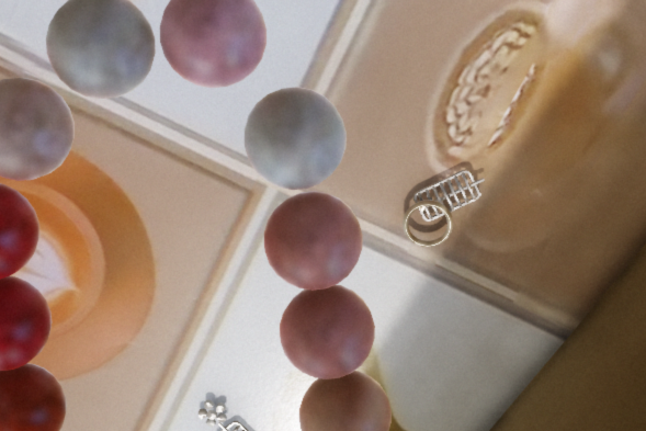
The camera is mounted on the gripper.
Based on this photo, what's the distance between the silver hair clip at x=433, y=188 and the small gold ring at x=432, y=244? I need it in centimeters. 1.5 cm
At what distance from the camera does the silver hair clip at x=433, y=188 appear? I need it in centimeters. 25.3 cm
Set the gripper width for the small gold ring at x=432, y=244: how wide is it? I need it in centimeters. 1.3 cm
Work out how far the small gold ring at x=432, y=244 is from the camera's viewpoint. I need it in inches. 10.1 in
